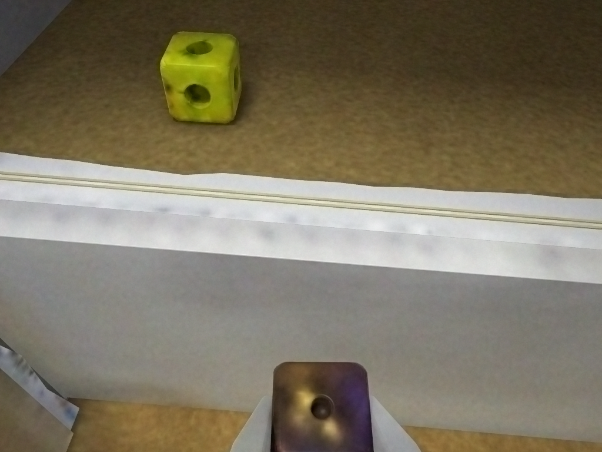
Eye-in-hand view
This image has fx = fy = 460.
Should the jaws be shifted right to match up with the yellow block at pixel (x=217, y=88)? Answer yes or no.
no

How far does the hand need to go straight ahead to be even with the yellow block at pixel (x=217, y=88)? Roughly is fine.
about 4 centimetres

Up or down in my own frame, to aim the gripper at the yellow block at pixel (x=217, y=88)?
up

